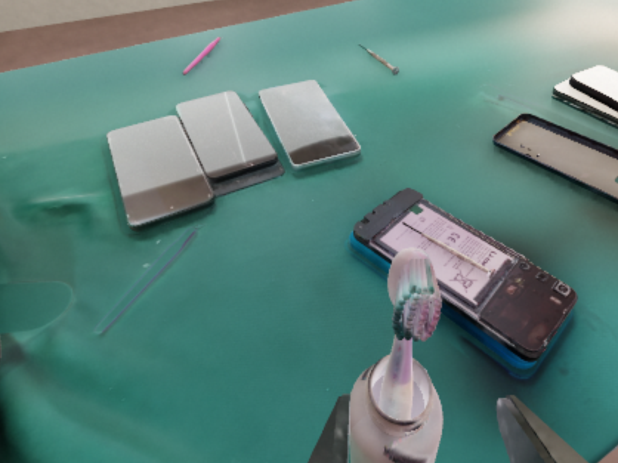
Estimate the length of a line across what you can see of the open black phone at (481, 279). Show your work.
True size ≈ 14.6 cm
Opposite edges: (391, 220), (557, 330)
Size in pixels = √((557 - 391)² + (330 - 220)²) = 199 px
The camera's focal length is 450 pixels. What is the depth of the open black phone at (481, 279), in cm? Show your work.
Depth = focal length · true size / size in pixels = 450 · 14.6 / 199 = 33.0 cm
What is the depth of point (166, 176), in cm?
43.4
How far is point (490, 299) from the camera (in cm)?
32.0
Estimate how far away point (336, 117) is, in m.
0.512
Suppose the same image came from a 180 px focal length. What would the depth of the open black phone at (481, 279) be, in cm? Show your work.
Depth = focal length · true size / size in pixels = 180 · 14.6 / 199 = 13.2 cm
